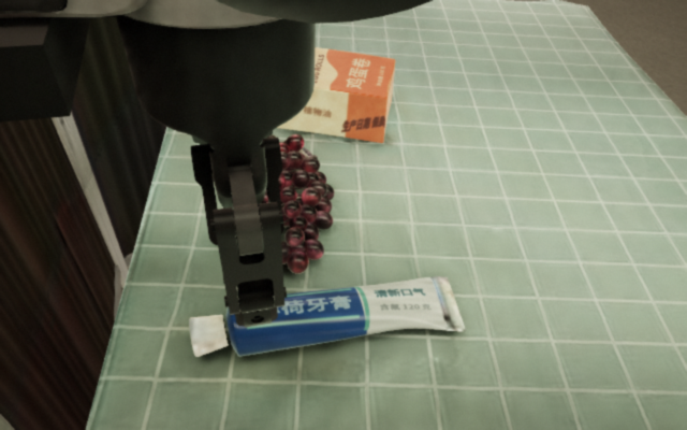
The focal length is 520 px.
The distance between the camera and the spot at (135, 253) comes out to 41.9 cm.
In terms of distance to the camera, between the spot at (607, 360) and the spot at (666, 225) the larger belongs to the spot at (666, 225).
Between the spot at (62, 14) and the spot at (244, 3), the more distant from the lens is the spot at (62, 14).
From the viewpoint of this photo, the spot at (201, 291) is 39.7 cm away.
The distance from the camera to the spot at (346, 98) is 50.9 cm.
